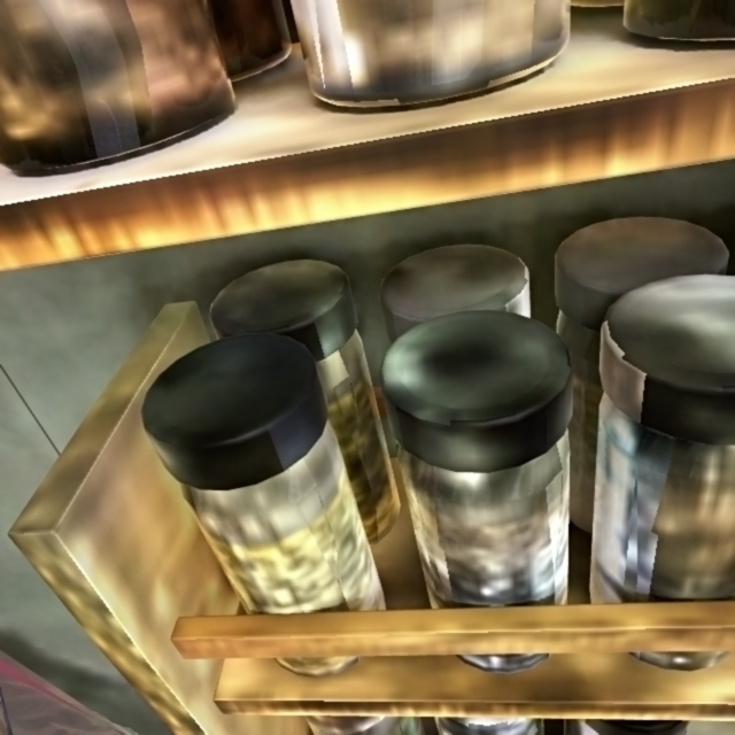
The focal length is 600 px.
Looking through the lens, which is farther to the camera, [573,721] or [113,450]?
[573,721]

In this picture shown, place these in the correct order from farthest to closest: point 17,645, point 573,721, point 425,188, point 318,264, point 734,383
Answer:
point 17,645 → point 573,721 → point 318,264 → point 734,383 → point 425,188

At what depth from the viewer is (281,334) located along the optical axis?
154mm

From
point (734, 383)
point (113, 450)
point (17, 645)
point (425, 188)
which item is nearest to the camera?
point (425, 188)

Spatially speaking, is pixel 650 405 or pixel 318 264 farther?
pixel 318 264

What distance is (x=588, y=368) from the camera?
16.0cm

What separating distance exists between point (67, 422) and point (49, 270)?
71 mm

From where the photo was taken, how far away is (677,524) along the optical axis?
12.7 cm

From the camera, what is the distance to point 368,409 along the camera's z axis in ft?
0.61

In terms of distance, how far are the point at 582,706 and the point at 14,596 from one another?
29.9 cm

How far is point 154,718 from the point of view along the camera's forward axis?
408 mm

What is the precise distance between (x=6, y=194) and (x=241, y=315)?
0.262ft

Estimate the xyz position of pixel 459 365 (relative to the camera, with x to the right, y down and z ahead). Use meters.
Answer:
(0.020, 0.000, 0.127)

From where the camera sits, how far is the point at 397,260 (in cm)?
19.6

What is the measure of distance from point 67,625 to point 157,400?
276mm

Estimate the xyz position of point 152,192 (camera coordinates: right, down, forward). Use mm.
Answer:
(-29, -23, 80)

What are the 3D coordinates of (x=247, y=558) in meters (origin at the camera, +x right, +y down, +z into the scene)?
(-0.029, 0.046, 0.143)

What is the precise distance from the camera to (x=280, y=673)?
0.18m

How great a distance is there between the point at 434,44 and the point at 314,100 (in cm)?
2.9

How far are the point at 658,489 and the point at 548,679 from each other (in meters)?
0.07

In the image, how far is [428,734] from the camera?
0.912ft

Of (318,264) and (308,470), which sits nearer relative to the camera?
(308,470)

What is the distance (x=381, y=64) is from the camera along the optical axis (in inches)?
3.04
